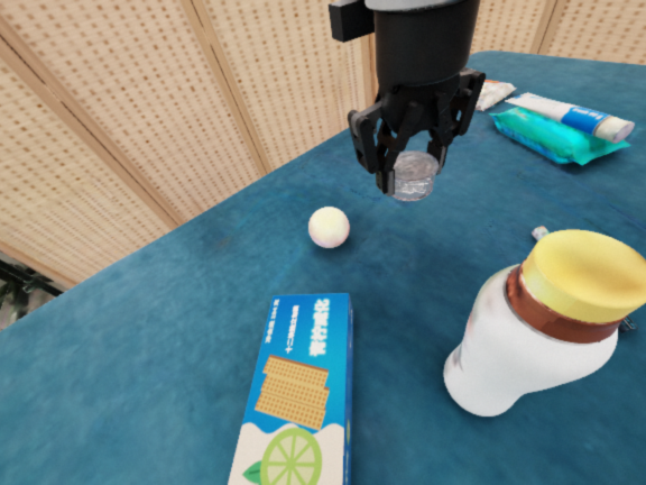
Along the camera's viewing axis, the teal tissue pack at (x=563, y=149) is 40.9 cm out.
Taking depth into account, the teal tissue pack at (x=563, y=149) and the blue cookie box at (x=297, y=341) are 50.4 cm apart.
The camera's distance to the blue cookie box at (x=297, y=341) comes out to 27.9 cm.
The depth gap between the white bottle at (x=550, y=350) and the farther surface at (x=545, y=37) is 87.9 cm.
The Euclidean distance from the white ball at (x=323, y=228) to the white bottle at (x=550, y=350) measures 28.1 cm.
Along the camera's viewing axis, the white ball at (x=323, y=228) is 37.2 cm out.
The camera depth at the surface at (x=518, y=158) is 45.9 cm.
